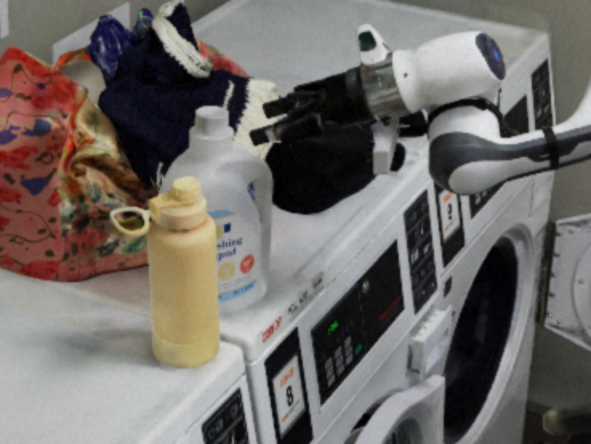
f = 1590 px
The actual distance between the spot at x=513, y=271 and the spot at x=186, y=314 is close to 1.5 m.
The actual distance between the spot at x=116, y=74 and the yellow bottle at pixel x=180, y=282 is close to 0.4 m.
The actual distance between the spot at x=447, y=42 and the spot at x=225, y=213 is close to 0.4 m.
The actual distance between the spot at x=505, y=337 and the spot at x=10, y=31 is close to 1.3 m.
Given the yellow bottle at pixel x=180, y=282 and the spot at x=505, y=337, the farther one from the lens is the spot at x=505, y=337.
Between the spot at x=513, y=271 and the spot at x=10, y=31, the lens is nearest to the spot at x=10, y=31.
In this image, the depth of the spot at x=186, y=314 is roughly 2.1 m.
